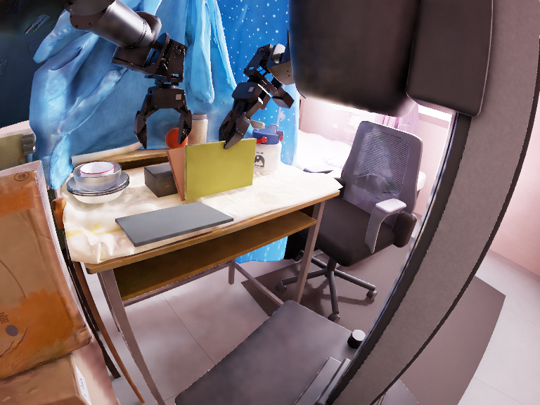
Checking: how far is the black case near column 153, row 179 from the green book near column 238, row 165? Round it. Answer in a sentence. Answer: The Euclidean distance from the black case near column 153, row 179 to the green book near column 238, row 165 measures 22 centimeters.
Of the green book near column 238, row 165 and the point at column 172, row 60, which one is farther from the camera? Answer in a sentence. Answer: In this photo, of the point at column 172, row 60 and the green book near column 238, row 165, the more distant one is the green book near column 238, row 165.
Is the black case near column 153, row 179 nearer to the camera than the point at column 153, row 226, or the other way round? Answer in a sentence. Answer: Depth-wise, of the point at column 153, row 226 and the black case near column 153, row 179, the nearer is the point at column 153, row 226.
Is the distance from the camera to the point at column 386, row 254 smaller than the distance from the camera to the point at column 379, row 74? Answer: No
